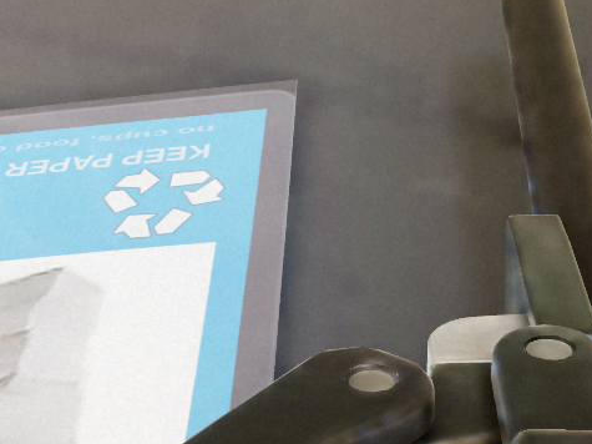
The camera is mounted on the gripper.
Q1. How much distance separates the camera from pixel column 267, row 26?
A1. 0.320 m

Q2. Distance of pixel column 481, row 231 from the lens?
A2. 0.238 m

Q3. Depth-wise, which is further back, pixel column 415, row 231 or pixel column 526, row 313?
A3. pixel column 415, row 231

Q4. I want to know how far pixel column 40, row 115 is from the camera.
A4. 0.292 m

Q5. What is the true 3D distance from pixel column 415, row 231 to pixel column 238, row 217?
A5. 0.035 m

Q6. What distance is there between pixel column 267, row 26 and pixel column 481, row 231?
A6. 0.106 m

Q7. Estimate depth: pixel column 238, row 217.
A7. 0.248 m

